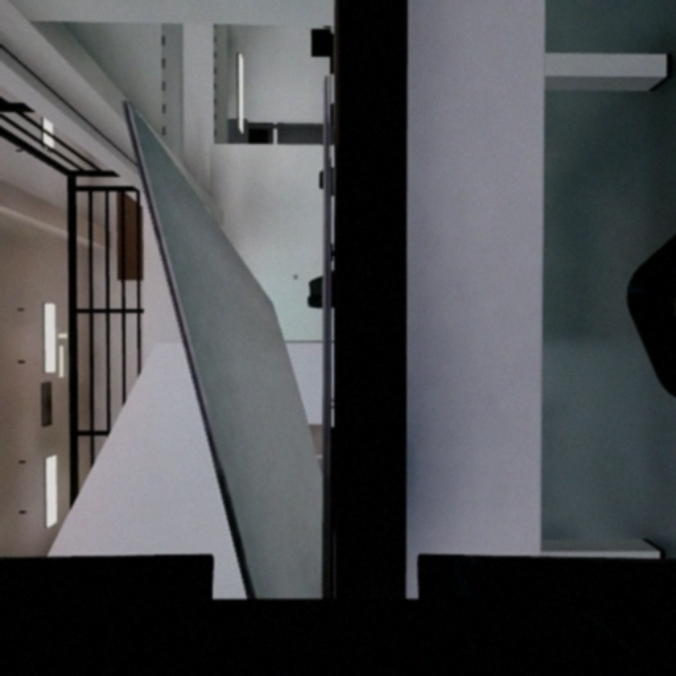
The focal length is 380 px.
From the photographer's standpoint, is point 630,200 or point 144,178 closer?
point 144,178

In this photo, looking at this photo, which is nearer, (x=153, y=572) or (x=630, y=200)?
(x=153, y=572)

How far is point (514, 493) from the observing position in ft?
0.508

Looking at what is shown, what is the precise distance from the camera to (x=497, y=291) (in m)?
0.153

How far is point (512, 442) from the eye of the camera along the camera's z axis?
154 millimetres

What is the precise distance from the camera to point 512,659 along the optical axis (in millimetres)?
19

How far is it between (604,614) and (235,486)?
67 mm

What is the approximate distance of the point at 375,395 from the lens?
12.0 centimetres

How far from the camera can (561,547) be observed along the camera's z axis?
2.878ft

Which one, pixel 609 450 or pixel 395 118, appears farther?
pixel 609 450

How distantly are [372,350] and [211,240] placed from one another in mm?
68

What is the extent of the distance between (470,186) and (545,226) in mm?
1407

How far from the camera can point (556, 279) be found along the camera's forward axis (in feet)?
4.190

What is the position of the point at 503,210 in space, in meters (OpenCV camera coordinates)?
(0.066, -0.051, 0.153)

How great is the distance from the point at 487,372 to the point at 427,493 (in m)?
0.054

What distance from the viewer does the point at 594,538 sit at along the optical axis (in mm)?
1091

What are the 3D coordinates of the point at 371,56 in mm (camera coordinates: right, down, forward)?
(10, -87, 118)
